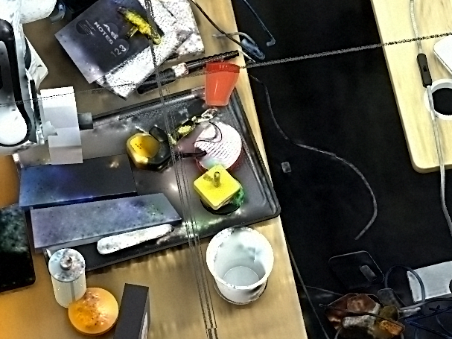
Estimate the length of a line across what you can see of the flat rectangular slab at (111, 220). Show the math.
Physical size ≈ 28.3 cm
Opposite edges: (32, 231), (177, 212)
Size in the image = √((177 − 32)² + (231 − 212)²) = 146 px
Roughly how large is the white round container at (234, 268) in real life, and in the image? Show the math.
Physical size ≈ 14.5 cm
Opposite edges: (225, 228), (259, 296)
Size in the image = √((259 − 225)² + (296 − 228)²) = 76 px
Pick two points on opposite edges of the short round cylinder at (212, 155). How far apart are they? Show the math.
Physical size ≈ 11.0 cm
Opposite edges: (201, 171), (234, 129)
Size in the image = √((234 − 201)² + (171 − 129)²) = 53 px
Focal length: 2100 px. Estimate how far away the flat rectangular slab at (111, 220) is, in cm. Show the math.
Distance = focal length × physical size / size in the image = 2100 × 28.3 / 146 = 407.1 cm
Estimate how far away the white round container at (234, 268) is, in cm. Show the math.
Distance = focal length × physical size / size in the image = 2100 × 14.5 / 76 = 400.7 cm
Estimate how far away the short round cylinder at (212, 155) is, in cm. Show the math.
Distance = focal length × physical size / size in the image = 2100 × 11.0 / 53 = 435.8 cm
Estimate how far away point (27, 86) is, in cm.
375.6
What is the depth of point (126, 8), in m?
4.279
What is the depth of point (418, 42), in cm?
425.1
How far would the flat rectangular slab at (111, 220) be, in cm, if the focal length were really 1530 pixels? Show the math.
Distance = focal length × physical size / size in the image = 1530 × 28.3 / 146 = 296.6 cm
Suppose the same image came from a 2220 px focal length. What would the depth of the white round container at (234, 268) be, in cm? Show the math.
Distance = focal length × physical size / size in the image = 2220 × 14.5 / 76 = 423.6 cm
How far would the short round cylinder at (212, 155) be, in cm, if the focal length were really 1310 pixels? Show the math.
Distance = focal length × physical size / size in the image = 1310 × 11.0 / 53 = 271.9 cm
